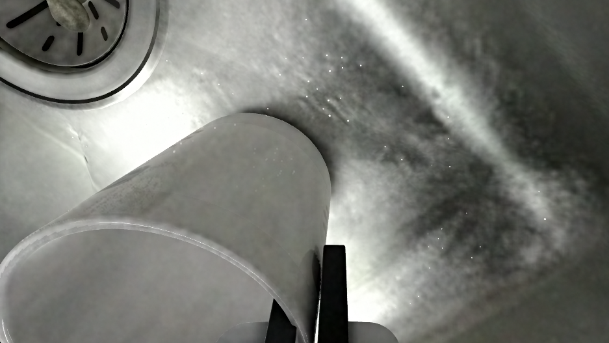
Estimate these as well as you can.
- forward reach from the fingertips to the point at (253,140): 3.0 centimeters
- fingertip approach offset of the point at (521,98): 4.7 centimeters
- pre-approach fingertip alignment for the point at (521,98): right by 8.4 centimeters, up by 4.6 centimeters
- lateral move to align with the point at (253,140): left by 2.4 centimeters
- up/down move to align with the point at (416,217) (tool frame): down by 2.3 centimeters
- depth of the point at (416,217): 16.5 centimeters
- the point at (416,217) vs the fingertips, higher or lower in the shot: higher
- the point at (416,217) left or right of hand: right
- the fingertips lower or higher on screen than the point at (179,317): higher
